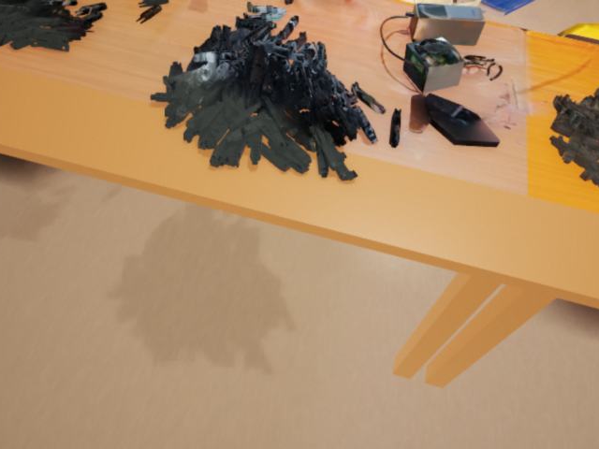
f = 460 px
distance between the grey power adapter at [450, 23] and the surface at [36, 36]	739 millimetres.
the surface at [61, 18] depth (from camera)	840 millimetres.
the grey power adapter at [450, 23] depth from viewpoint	847 millimetres.
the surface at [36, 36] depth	804 millimetres.
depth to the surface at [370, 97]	773 millimetres.
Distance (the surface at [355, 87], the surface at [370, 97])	34 millimetres.
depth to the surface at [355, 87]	785 millimetres.
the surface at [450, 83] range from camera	812 millimetres.
